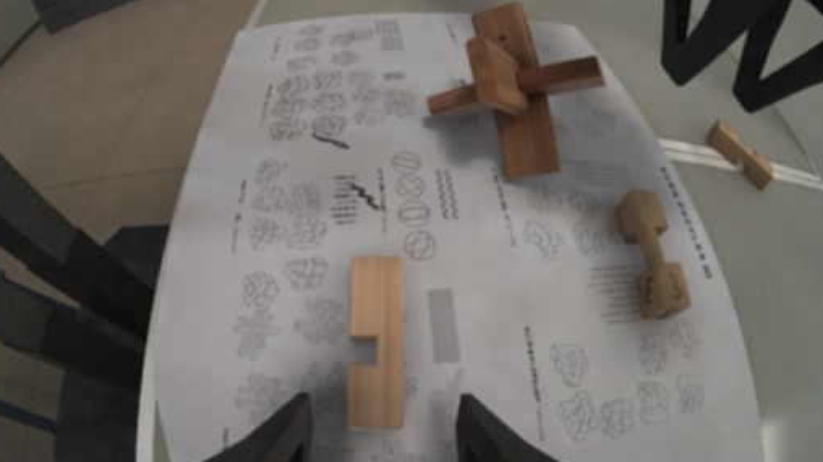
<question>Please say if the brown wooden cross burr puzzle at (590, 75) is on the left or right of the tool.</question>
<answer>Relative to my fingers, the brown wooden cross burr puzzle at (590, 75) is on my right.</answer>
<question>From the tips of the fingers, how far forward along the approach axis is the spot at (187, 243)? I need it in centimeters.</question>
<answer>Depth-wise, along the approach, the spot at (187, 243) lies in front of the fingers by 7.5 cm.</answer>
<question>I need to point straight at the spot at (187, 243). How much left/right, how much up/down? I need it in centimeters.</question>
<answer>Relative to where the gripper currently aims, the spot at (187, 243) lies 9.5 cm left and 2.5 cm up.</answer>
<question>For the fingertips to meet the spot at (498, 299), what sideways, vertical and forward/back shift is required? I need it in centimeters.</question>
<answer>To land the fingertips on the spot at (498, 299), translate the gripper 4.7 cm right, 0.9 cm up and 5.5 cm forward.</answer>
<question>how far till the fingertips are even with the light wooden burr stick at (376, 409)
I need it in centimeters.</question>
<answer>The gripper's remaining advance to be level with the light wooden burr stick at (376, 409) is 0.9 cm.</answer>
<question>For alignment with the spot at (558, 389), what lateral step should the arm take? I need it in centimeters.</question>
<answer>Lining my fingers up with the spot at (558, 389) takes a sideways move of 6.9 cm right.</answer>
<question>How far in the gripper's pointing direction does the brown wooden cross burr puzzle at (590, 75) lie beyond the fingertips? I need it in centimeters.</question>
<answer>The approach-axis offset between the TCP and the brown wooden cross burr puzzle at (590, 75) is 7.1 cm.</answer>
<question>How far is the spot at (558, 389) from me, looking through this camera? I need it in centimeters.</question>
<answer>Judging by eye, the spot at (558, 389) is 13.3 cm from the camera.</answer>
